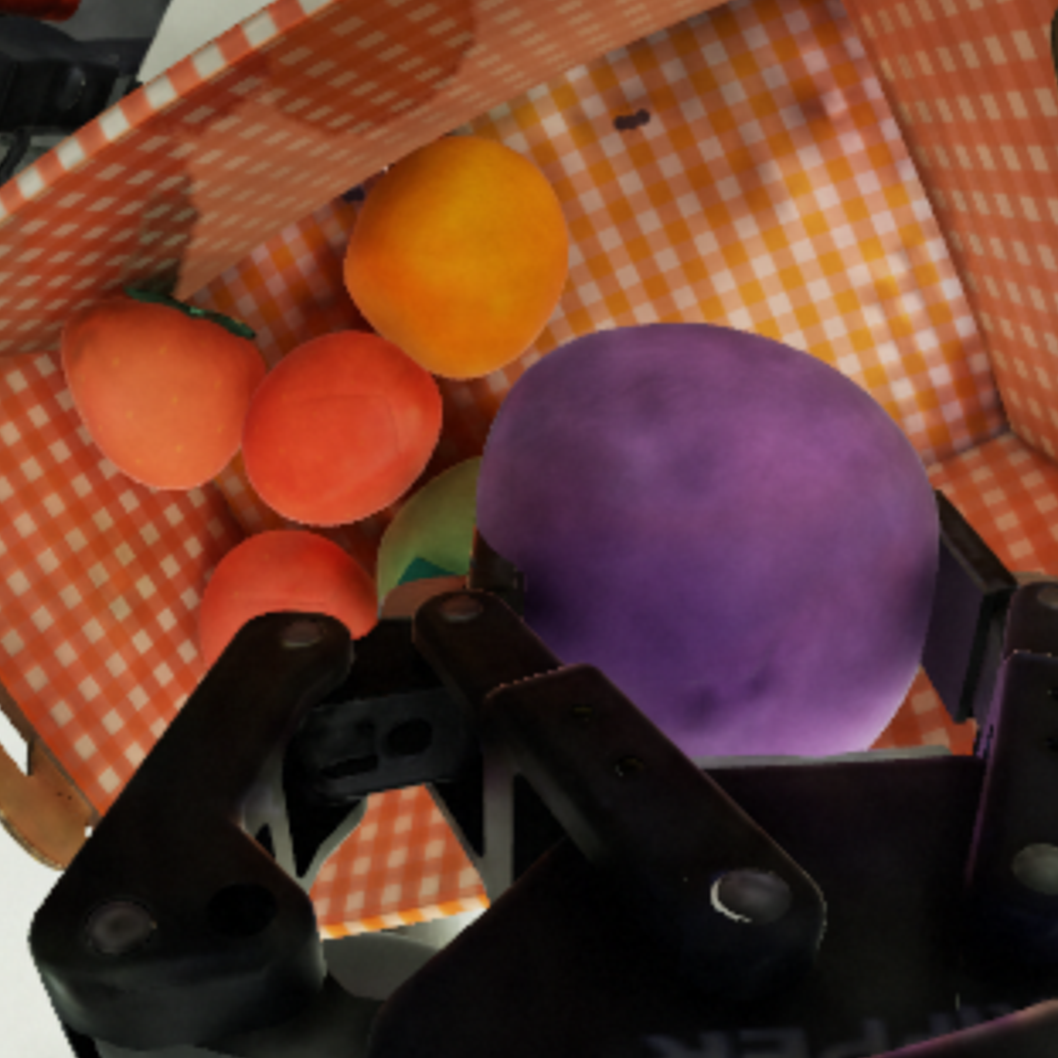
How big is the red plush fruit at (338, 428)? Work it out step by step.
True size ≈ 4.9 cm
Edge pixels: (265, 502), (411, 357)
Size in pixels = sqrt((411 - 265)^2 + (502 - 357)^2) = 206 px
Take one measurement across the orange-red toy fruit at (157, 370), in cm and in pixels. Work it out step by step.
True size ≈ 4.3 cm
Edge pixels: (124, 472), (180, 302)
Size in pixels = sqrt((180 - 124)^2 + (472 - 302)^2) = 179 px
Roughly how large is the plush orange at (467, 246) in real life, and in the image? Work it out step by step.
True size ≈ 5.1 cm
Edge pixels: (392, 343), (532, 163)
Size in pixels = sqrt((532 - 392)^2 + (343 - 163)^2) = 228 px
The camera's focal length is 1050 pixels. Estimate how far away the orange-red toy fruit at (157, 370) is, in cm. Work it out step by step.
Distance from the camera = focal length * true size / size in pixels = 1050 * 4.3 / 179 = 25.2 cm
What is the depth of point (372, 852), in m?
0.24
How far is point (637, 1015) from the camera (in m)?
0.07
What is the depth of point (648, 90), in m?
0.23
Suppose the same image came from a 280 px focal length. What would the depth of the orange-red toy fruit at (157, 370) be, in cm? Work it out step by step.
Distance from the camera = focal length * true size / size in pixels = 280 * 4.3 / 179 = 6.7 cm
